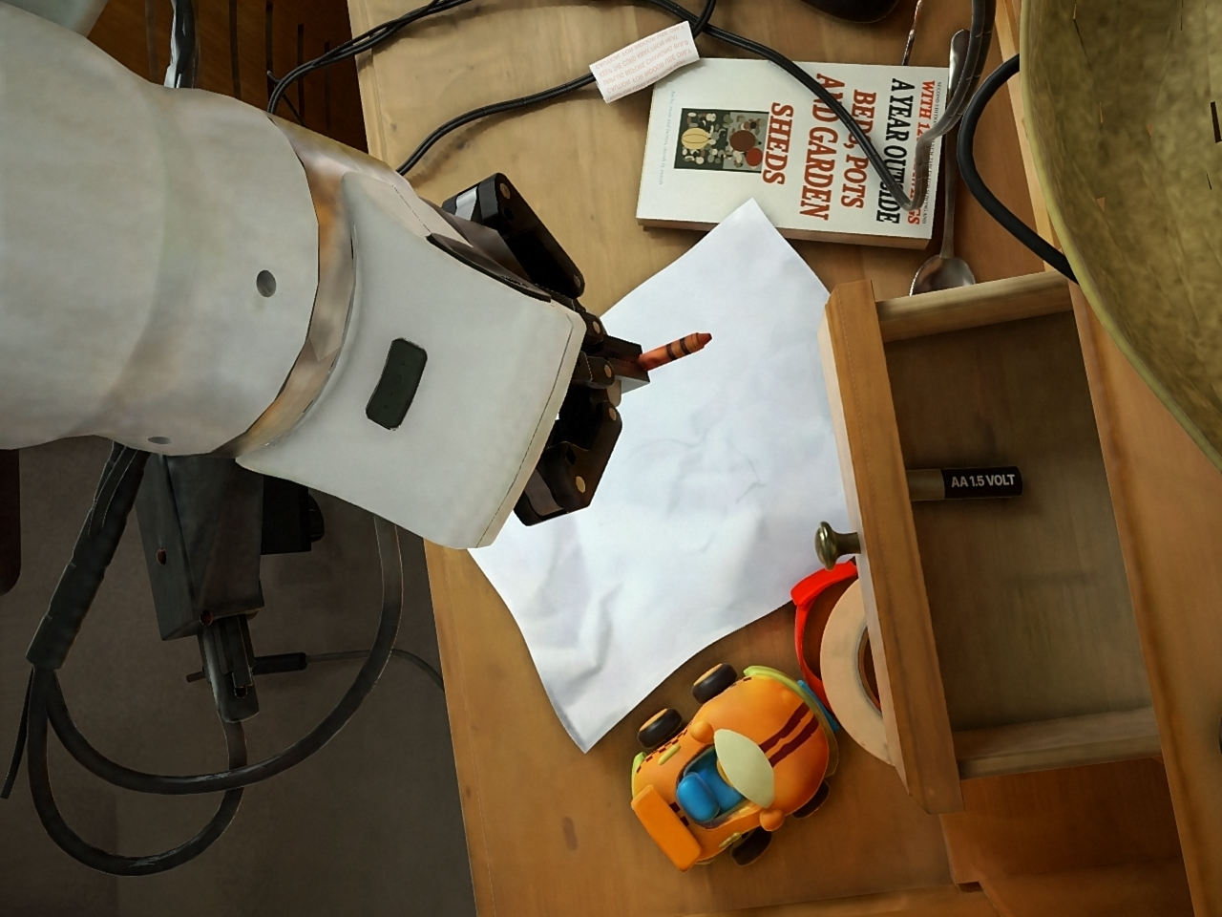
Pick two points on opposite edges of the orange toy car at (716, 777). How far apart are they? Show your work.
Actual span ≈ 12.4 cm
Opposite edges: (649, 833), (816, 696)
Apparent span = √((816 − 649)² + (833 − 696)²) = 216 px
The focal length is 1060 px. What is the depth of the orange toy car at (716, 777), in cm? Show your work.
Distance = focal length × actual span / apparent span = 1060 × 12.4 / 216 = 60.9 cm
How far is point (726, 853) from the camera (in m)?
0.643
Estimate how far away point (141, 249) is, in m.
0.198
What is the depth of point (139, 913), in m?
1.448
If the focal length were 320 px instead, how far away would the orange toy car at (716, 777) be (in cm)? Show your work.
Distance = focal length × actual span / apparent span = 320 × 12.4 / 216 = 18.4 cm
